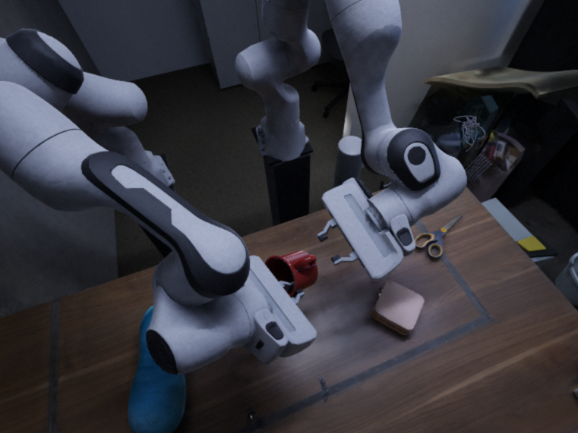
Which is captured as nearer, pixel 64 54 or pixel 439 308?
pixel 64 54

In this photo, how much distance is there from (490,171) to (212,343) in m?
1.876

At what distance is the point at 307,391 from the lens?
0.728 meters

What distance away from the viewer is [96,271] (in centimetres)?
161.5

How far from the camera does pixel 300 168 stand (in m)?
1.192

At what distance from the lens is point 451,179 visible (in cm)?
58.6

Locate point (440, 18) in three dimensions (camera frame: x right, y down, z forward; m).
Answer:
(0.726, -0.951, 1.548)

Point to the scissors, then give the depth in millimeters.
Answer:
(436, 239), 921 millimeters

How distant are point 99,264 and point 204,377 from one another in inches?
48.32

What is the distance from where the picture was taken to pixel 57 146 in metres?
0.411

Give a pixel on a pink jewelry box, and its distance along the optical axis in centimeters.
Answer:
(401,313), 77.4 centimeters

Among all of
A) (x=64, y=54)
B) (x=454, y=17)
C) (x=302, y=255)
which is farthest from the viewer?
(x=454, y=17)

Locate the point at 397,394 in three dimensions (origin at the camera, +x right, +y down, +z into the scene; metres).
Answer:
(0.243, 0.399, 0.719)

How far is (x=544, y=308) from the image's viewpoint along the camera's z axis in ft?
2.672

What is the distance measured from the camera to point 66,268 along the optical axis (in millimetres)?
1370

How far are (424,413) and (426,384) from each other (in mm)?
60

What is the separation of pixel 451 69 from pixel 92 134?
186.2cm

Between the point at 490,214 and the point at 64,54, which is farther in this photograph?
the point at 490,214

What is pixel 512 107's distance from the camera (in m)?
1.746
